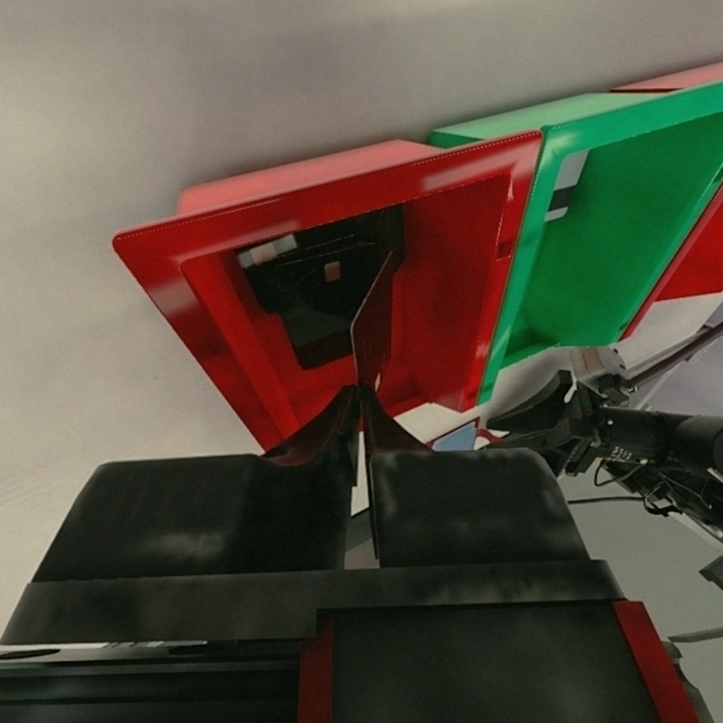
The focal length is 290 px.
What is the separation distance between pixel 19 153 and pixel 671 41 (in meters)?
0.323

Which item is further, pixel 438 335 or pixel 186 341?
pixel 438 335

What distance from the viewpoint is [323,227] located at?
0.469 ft

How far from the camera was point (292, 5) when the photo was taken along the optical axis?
10.5cm

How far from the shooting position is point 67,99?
99mm

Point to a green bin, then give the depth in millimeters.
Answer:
(646, 180), 154 millimeters

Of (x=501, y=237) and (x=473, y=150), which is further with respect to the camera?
(x=501, y=237)

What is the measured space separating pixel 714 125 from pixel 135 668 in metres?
0.243

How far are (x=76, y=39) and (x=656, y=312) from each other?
1.923ft

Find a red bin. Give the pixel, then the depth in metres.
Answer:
(700, 259), 0.233 metres

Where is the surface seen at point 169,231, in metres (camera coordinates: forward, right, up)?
(0.067, -0.044, 0.030)

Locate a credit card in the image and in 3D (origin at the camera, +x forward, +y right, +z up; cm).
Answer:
[370,318], at (13.0, 0.4, 1.9)

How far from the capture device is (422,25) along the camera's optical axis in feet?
0.400

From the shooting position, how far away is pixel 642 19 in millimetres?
154

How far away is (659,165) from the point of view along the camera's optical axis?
14.8cm

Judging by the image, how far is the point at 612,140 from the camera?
0.098 metres

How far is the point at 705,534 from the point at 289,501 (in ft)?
1.922

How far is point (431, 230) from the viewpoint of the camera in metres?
0.142

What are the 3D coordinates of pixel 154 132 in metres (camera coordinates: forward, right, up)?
(0.111, -0.078, 0.086)

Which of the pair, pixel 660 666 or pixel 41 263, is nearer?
pixel 660 666
